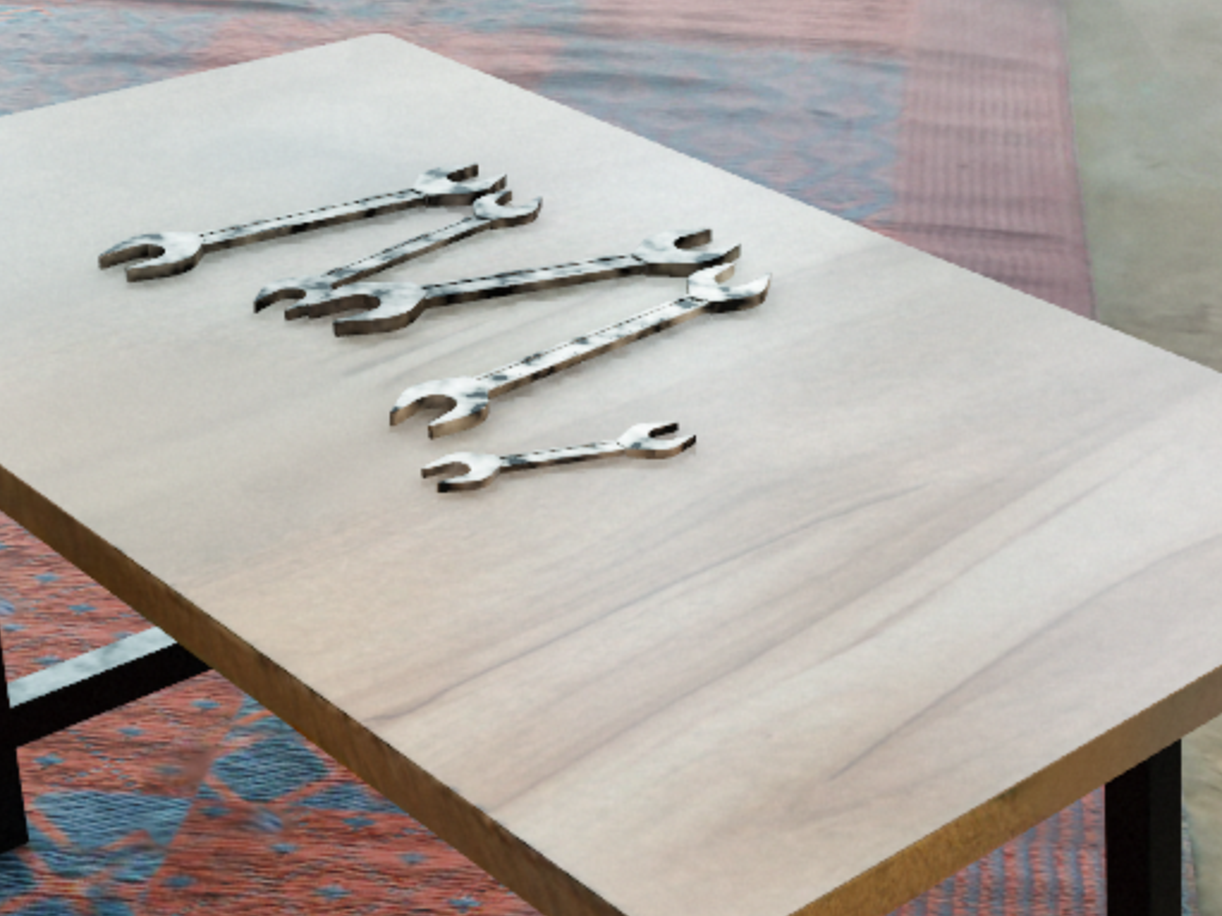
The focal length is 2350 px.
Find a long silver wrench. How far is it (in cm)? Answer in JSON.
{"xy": [658, 247], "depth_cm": 93.4}
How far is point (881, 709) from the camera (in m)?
0.661
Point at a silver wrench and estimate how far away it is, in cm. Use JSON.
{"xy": [441, 182], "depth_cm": 98.8}
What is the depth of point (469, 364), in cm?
84.8
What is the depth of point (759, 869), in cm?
59.4
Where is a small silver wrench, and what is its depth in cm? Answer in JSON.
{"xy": [465, 462], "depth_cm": 77.3}
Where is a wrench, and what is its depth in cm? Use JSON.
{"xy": [269, 292], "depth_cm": 88.5}
